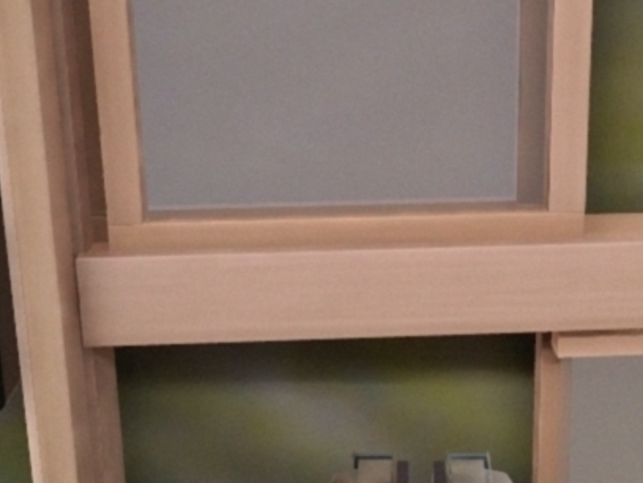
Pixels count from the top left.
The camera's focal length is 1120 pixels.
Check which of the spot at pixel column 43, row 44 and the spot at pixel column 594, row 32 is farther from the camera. spot at pixel column 594, row 32
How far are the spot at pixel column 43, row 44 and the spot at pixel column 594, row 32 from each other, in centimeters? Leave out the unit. 7.1
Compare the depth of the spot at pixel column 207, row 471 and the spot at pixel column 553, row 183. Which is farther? spot at pixel column 207, row 471
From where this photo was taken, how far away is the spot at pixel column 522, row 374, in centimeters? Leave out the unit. 16.3
